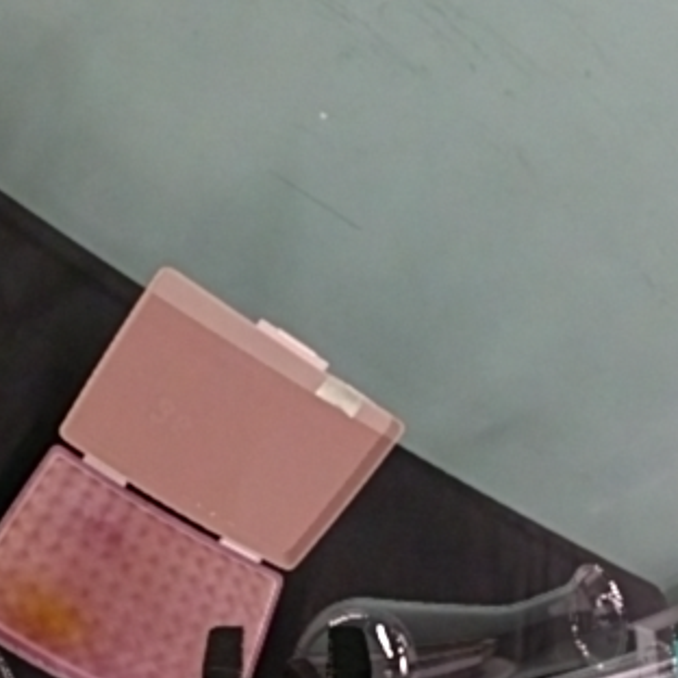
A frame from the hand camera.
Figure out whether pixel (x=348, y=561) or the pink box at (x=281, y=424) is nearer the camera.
the pink box at (x=281, y=424)
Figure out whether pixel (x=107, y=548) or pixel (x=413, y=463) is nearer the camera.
pixel (x=107, y=548)
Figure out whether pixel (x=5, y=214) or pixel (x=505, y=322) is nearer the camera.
pixel (x=5, y=214)
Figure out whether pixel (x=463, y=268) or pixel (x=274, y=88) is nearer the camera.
pixel (x=274, y=88)
